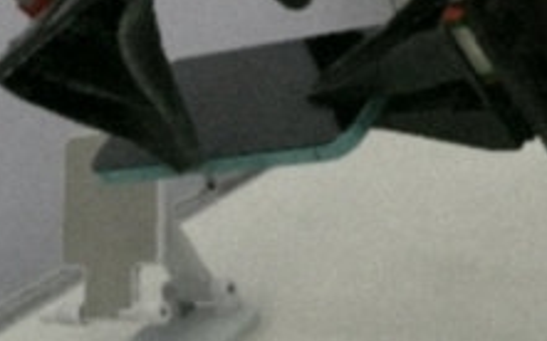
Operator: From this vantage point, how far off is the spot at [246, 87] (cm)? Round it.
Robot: That's 76 centimeters.
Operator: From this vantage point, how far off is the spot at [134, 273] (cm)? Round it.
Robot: That's 93 centimeters.
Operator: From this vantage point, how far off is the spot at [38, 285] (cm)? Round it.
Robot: That's 118 centimeters.
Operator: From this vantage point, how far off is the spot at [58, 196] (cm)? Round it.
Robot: That's 121 centimeters.
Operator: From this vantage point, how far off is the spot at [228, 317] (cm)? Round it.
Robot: That's 99 centimeters.
